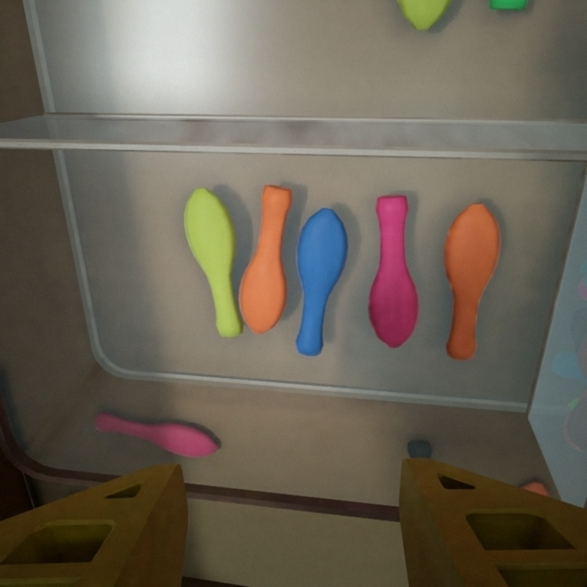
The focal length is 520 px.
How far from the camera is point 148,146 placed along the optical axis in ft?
0.328

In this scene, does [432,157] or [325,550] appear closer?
[432,157]

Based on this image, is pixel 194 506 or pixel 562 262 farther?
pixel 194 506

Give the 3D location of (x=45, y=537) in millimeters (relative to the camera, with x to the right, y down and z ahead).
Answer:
(-34, 33, 70)

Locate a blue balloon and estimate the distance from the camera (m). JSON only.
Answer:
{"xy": [325, 241], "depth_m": 0.148}

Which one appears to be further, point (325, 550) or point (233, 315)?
point (325, 550)

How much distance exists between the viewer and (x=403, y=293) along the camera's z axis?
0.499 ft

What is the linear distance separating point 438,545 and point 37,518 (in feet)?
0.177

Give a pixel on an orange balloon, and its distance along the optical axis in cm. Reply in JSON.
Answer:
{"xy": [476, 248], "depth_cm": 14.3}

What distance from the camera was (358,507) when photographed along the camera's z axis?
0.439 ft

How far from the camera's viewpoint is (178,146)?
0.099 meters

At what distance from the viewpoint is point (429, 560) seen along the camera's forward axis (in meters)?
0.072

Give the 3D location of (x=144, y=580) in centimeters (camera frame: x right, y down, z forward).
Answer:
(-2.0, 3.8, 6.8)

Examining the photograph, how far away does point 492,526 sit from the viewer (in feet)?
0.234

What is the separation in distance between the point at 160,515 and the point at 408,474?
0.040m

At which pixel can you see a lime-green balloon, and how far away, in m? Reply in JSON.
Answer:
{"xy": [216, 230], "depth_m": 0.152}

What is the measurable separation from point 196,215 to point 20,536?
3.95 inches

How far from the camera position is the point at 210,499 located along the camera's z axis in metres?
0.139

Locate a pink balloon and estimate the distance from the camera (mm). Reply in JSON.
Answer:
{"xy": [400, 289], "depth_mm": 152}

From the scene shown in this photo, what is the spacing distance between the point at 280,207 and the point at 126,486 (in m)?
0.088

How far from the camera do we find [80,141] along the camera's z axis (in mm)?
102
